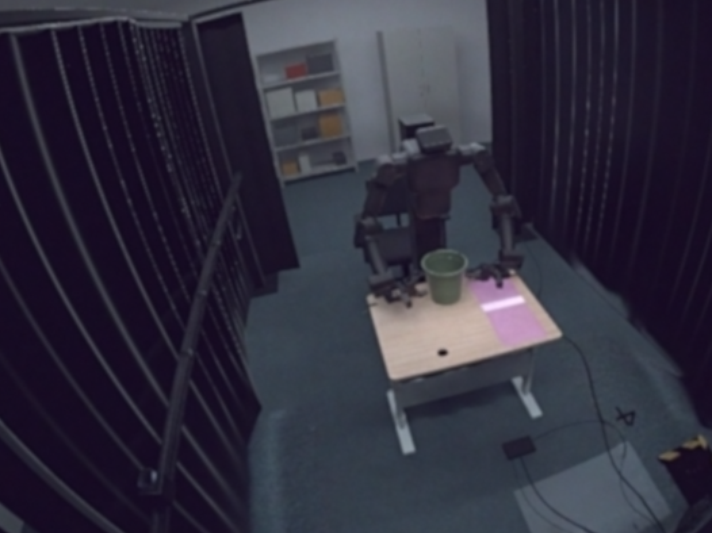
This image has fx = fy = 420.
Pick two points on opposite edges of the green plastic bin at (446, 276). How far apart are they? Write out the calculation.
Real size: about 27.8 cm
Opposite edges: (445, 250), (445, 305)
Size in the image = 305 - 250 = 55 px
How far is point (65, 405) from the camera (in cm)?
76.7
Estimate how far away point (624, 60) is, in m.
1.944
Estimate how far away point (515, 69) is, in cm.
280.4
